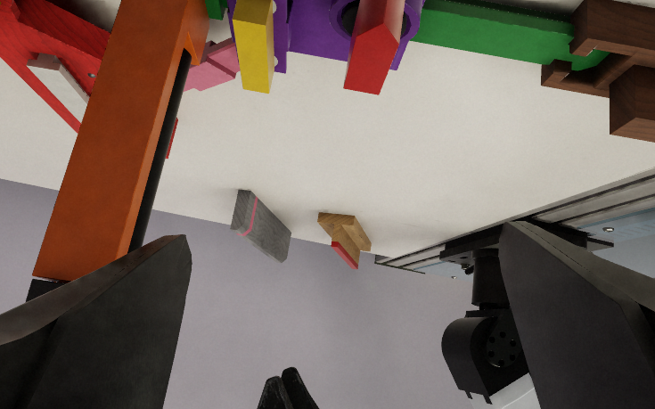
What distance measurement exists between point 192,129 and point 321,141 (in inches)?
4.11

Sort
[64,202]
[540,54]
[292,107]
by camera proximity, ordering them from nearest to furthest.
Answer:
[64,202]
[540,54]
[292,107]

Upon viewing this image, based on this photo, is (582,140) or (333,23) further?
(582,140)

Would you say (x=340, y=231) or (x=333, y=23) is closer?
(x=333, y=23)

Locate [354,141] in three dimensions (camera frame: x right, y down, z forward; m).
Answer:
(0.020, -0.047, 0.392)

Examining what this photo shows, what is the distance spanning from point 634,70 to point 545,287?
0.143 m

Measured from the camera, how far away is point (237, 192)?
1.922 ft

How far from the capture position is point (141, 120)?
7.27 inches

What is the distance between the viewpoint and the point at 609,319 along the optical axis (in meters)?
0.089

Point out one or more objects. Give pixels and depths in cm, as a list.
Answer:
- red pointed block [371,58]: 17.7 cm
- orange rectangular post [84,207]: 17.6 cm
- grey plank [273,242]: 66.3 cm

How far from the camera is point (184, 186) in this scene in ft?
1.951

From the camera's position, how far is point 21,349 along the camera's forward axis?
79mm

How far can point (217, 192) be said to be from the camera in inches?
23.57

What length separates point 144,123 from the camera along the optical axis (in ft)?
0.605

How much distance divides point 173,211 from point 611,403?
27.28 inches

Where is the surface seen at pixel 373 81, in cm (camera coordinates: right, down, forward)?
(1.7, -4.5, 19.2)

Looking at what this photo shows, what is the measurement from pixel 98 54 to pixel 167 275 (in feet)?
0.554

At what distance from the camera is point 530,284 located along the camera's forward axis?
0.126 meters
